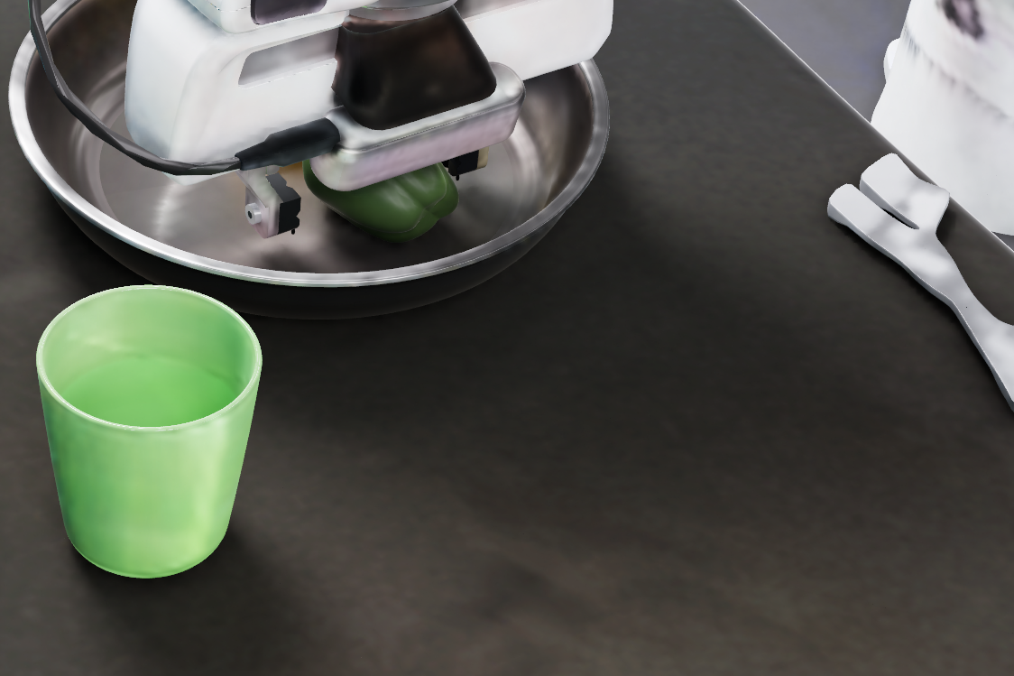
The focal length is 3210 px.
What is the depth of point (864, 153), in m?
1.354
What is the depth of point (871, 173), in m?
1.330
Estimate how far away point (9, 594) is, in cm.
110.6
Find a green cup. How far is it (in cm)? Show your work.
Pixel: (183, 378)
Endpoints: (137, 285), (180, 572)
Size in pixels = √((180 − 137)² + (572 − 285)²) = 290 px
Physical size ≈ 10.0 cm
Distance from the camera = focal length × physical size ÷ size in pixels = 3210 × 10.0 ÷ 290 = 110.7 cm
